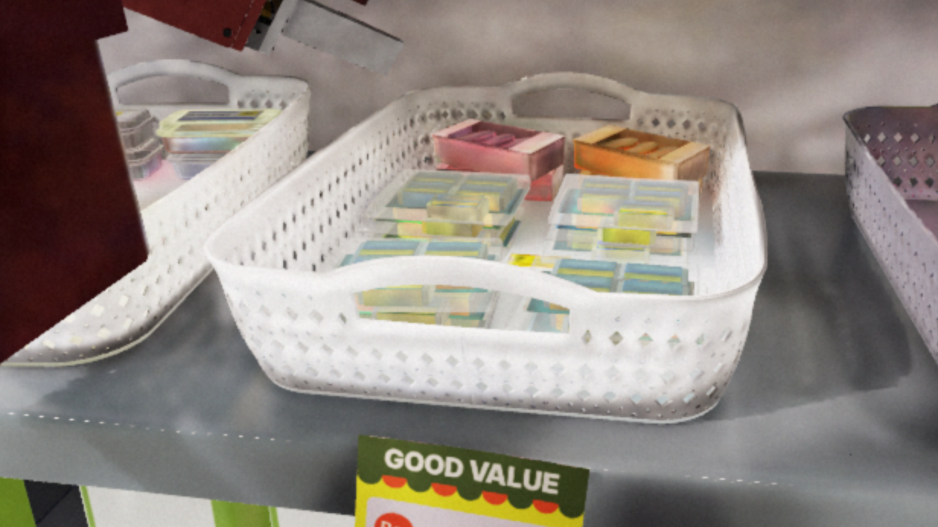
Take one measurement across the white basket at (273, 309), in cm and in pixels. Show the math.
Real size: about 26.7 cm
Edge pixels: (233, 215), (767, 261)
Apparent size = sqrt((767 - 233)^2 + (261 - 215)^2) = 536 px
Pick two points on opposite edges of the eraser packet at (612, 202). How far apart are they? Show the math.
Real size: about 9.1 cm
Edge pixels: (556, 199), (698, 207)
Apparent size = sqrt((698 - 556)^2 + (207 - 199)^2) = 142 px
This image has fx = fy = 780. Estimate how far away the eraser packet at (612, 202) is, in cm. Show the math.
Depth = focal length * real size / apparent size = 780 * 9.1 / 142 = 50.0 cm
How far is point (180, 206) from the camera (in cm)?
42.4
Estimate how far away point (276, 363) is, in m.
0.360
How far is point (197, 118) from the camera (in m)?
0.607
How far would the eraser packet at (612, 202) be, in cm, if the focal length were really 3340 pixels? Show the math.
Depth = focal length * real size / apparent size = 3340 * 9.1 / 142 = 214.0 cm
